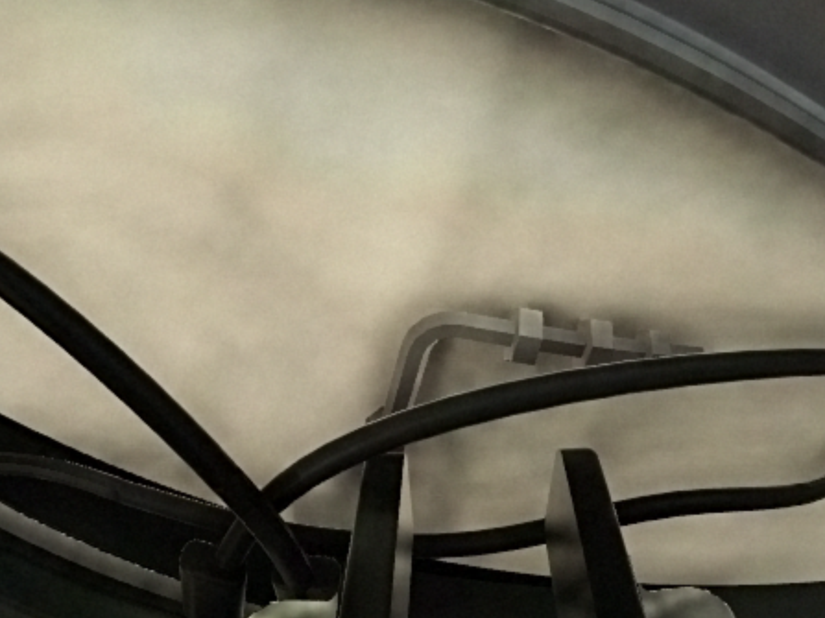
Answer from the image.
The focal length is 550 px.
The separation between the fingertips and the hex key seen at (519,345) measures 1in.
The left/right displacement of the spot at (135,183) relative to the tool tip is 2in left.
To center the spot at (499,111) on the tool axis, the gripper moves 0in right and 2in up.
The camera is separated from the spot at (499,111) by 3in.
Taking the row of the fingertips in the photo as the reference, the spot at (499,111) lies above it.
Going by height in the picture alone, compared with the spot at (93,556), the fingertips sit higher.
